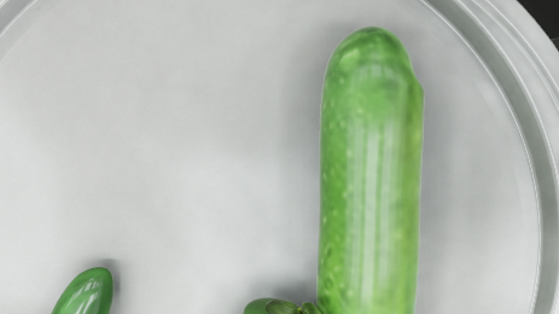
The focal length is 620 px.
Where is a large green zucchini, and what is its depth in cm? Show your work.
Position in the image: (356, 198)
Edge pixels: (317, 246), (419, 249)
Apparent size = sqrt((419 - 317)^2 + (249 - 246)^2) = 102 px
Physical size ≈ 4.0 cm
Depth = focal length * physical size / apparent size = 620 * 4.0 / 102 = 24.3 cm
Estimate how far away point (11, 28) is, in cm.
24.2
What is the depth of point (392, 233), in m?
0.230
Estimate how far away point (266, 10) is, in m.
0.246
